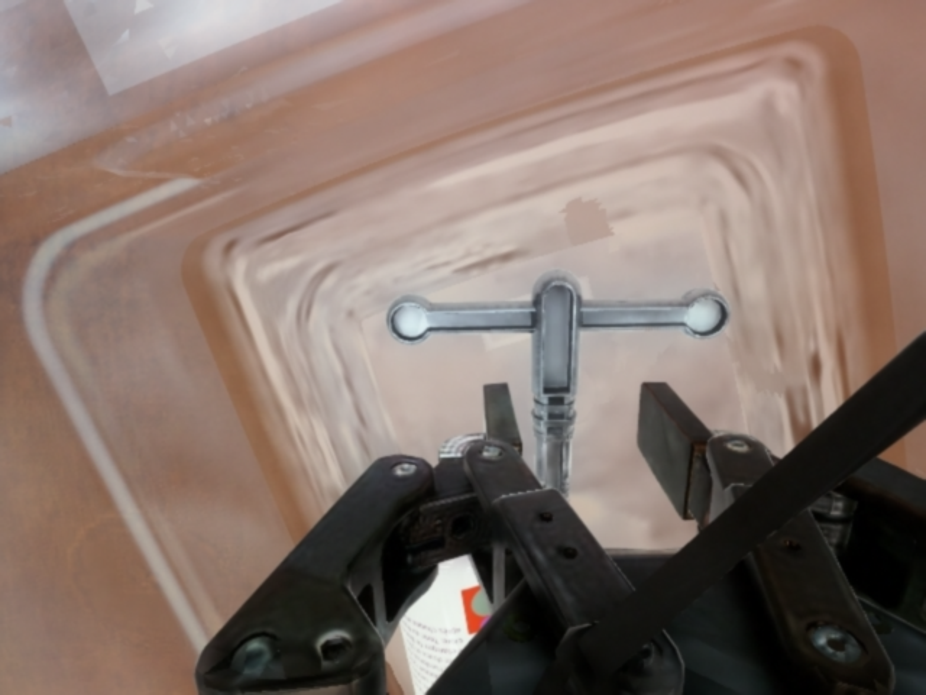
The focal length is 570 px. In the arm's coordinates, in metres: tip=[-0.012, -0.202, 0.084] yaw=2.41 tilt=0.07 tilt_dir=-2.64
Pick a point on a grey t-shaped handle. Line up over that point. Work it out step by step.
Grey t-shaped handle: at (415, 314)
Spot straight below the gripper: (549, 377)
Error right in the picture ≈ -0.047 m
Error up in the picture ≈ 0.024 m
Picture right, in the arm's axes = (cos(yaw), sin(yaw)) = (cos(2.41), sin(2.41)) = (-0.744, 0.668)
Picture up, in the arm's axes = (-sin(yaw), cos(yaw)) = (-0.668, -0.744)
Move = error right · picture right + error up · picture up = -0.047 · (-0.744, 0.668) + 0.024 · (-0.668, -0.744) = (0.019, -0.049) m
New position = tip + move = (-0.012, -0.202) + (0.019, -0.049) = (0.007, -0.251) m
Distance to move = √(0.019² + (-0.049)²) = 0.053 m
Lined up before moving (within 0.02 m)? 0.053 ≥ 0.02, so no
